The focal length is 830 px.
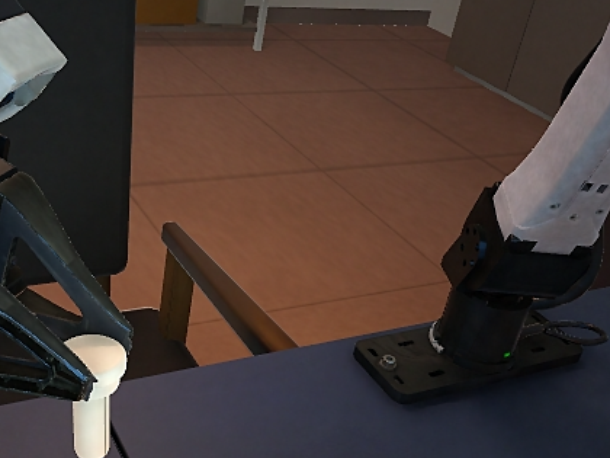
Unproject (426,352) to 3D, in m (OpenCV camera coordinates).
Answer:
(0.098, 0.100, 0.676)

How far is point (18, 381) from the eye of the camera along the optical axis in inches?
11.58

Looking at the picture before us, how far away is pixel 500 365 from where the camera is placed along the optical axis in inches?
26.25

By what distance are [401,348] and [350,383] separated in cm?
6.0

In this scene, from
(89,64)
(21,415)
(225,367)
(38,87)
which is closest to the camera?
(38,87)

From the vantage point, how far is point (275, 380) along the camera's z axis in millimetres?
624

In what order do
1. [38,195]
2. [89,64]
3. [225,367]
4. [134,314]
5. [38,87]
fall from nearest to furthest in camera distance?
[38,87] < [38,195] < [225,367] < [89,64] < [134,314]

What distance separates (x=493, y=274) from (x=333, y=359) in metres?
0.146

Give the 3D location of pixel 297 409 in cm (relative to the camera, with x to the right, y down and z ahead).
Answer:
(-0.6, 13.1, 60.0)

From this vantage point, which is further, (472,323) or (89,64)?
(89,64)

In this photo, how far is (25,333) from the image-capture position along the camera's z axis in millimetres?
282

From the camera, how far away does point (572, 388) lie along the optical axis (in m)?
0.689

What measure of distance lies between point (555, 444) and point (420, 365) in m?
0.113

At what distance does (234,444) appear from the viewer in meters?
0.555

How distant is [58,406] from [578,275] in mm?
377

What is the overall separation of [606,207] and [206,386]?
301mm

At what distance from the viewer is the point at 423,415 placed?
24.49 inches

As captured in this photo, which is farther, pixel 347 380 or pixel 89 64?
pixel 89 64

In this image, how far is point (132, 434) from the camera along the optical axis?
54.4 cm

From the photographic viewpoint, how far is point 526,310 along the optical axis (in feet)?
2.147

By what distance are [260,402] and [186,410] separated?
0.184 ft

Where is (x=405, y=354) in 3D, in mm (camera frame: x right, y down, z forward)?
(81, 100, 669)

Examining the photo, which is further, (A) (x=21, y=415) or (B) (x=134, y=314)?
(B) (x=134, y=314)
